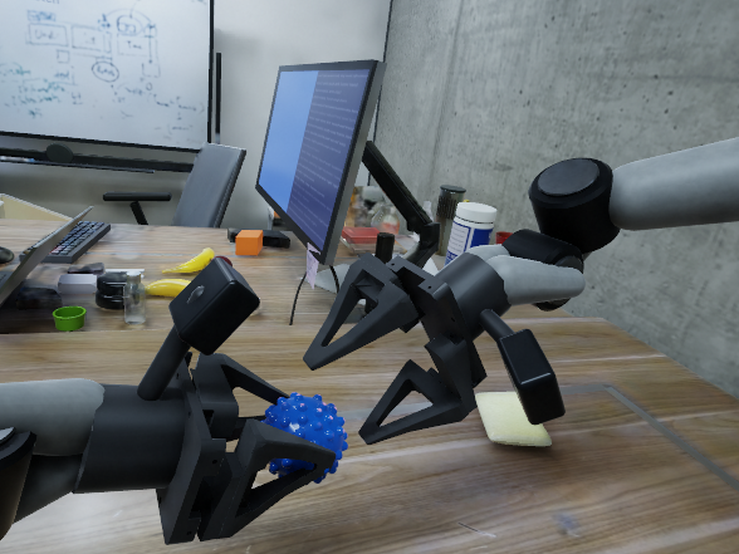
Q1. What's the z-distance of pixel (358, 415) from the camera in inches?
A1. approximately 25.2 inches

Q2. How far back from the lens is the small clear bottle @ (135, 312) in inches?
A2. approximately 33.5 inches

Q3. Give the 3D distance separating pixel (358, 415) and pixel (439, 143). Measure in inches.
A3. approximately 57.3 inches

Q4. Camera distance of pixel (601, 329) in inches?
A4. approximately 40.1 inches

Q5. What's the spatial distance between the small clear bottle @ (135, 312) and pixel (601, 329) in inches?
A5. approximately 36.6 inches

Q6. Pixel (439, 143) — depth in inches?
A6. approximately 73.8 inches

